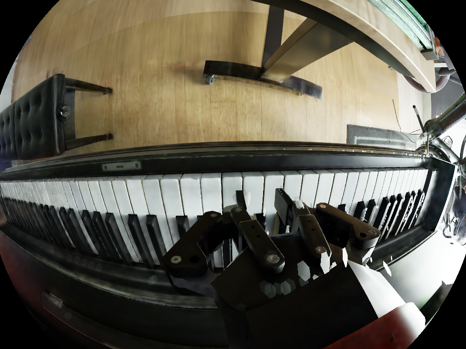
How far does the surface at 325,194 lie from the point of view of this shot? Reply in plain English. The camera sees the surface at 325,194 at a depth of 0.199 m.
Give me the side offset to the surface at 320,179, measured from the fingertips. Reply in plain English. The horizontal offset in the image from the tool tip to the surface at 320,179 is 0.082 m right.
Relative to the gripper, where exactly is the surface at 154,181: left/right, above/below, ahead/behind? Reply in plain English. Expressed in the hand's own frame, the displacement to the surface at 154,181 is 0.115 m left, 0.014 m up and 0.018 m forward.
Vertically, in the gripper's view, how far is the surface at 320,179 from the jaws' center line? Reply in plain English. In the gripper frame, the vertical correction needed to align with the surface at 320,179 is 0.012 m up.
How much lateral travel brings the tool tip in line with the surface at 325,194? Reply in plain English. Compared with the fingertips, the surface at 325,194 sits off to the side by 0.096 m right.
